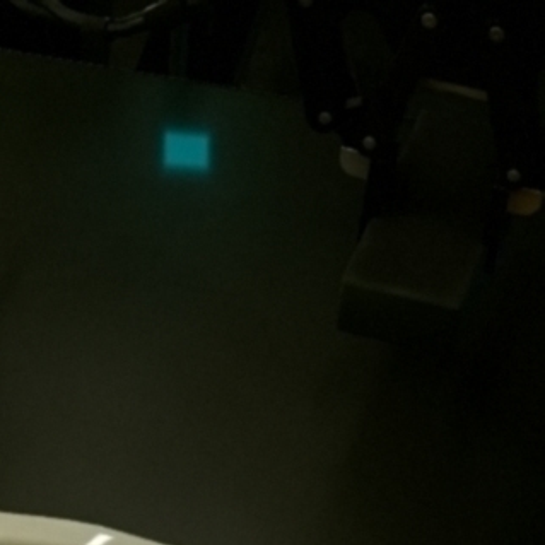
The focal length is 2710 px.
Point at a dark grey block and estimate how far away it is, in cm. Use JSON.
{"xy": [398, 281], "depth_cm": 102.6}
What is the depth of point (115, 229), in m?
1.171
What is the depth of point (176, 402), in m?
1.088
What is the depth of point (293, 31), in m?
1.029
